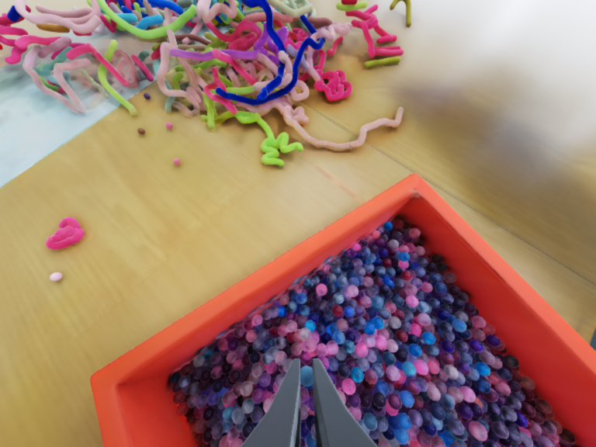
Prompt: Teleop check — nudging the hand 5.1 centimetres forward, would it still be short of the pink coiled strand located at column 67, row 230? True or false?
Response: true

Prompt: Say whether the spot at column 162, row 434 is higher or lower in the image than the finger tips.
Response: lower

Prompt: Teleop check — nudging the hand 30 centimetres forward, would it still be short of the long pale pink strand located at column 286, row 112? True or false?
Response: false

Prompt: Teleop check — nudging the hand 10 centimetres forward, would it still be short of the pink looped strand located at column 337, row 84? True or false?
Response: true

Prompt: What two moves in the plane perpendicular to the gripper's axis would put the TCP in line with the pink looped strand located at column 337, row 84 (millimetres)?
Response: right 40 millimetres and up 198 millimetres

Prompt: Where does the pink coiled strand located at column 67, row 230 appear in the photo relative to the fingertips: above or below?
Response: above

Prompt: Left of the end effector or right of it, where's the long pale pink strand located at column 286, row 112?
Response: left

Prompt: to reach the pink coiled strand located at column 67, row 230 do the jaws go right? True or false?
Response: false

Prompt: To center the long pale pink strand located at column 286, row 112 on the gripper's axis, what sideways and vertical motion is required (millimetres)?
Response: left 19 millimetres and up 159 millimetres

